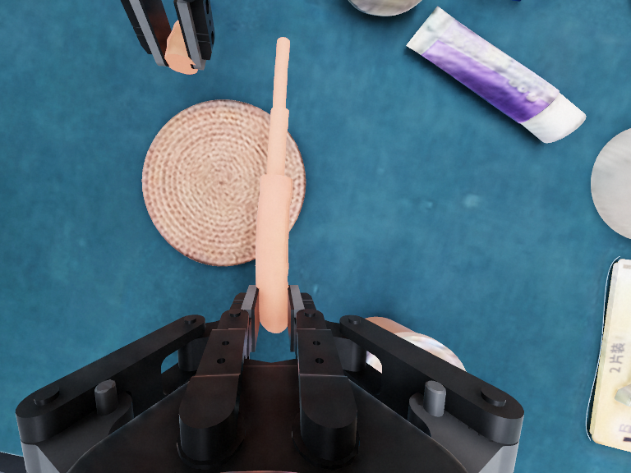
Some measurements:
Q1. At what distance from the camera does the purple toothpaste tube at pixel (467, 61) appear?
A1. Roughly 10.5in

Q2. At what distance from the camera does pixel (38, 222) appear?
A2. Roughly 8.3in

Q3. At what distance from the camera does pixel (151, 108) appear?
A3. Roughly 9.1in

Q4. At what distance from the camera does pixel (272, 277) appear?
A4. Roughly 5.6in

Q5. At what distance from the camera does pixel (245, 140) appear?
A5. Roughly 9.6in

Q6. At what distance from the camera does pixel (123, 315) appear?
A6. Roughly 9.0in

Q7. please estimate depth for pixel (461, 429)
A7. Roughly 2.9in

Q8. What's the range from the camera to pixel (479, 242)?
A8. Roughly 11.5in

